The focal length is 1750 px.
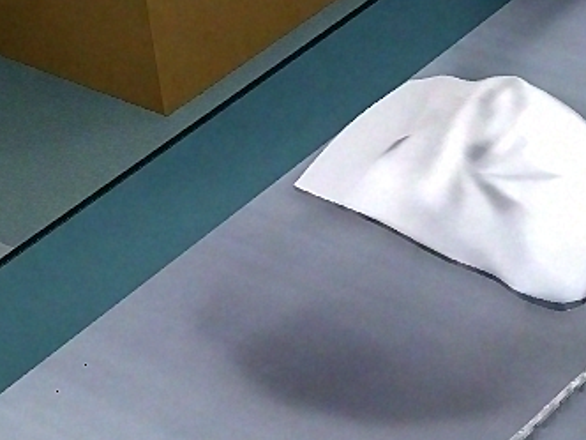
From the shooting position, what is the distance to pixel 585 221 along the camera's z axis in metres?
0.54

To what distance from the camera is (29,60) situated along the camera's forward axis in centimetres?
218.8

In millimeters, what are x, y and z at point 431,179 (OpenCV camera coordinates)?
(44, -13, 559)

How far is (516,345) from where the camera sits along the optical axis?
49.6cm

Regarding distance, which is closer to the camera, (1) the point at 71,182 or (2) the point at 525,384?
(2) the point at 525,384

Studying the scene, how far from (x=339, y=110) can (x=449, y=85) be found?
0.04 m

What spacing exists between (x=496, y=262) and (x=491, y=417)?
6.6cm

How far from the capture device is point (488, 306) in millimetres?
511

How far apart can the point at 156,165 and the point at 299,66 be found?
2.98 inches

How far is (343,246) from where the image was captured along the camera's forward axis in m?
0.54

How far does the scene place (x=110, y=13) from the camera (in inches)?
80.00

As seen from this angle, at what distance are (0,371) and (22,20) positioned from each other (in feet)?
5.52

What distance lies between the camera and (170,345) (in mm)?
512

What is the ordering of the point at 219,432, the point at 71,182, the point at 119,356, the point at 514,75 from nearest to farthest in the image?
1. the point at 219,432
2. the point at 119,356
3. the point at 514,75
4. the point at 71,182

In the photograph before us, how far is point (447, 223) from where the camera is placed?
0.54 m

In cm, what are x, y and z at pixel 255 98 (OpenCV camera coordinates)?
(-1.3, -4.3, 62.3)

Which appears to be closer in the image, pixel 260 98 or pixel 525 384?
pixel 525 384
